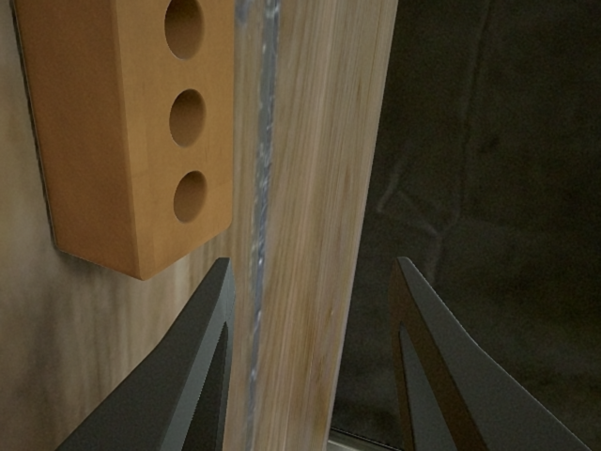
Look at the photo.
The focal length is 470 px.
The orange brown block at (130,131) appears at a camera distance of 13.3 centimetres.
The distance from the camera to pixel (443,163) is 52.8 centimetres.
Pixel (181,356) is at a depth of 8.0 centimetres.
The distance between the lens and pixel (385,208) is 57.2 centimetres.
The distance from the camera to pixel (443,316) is 9.1 centimetres.
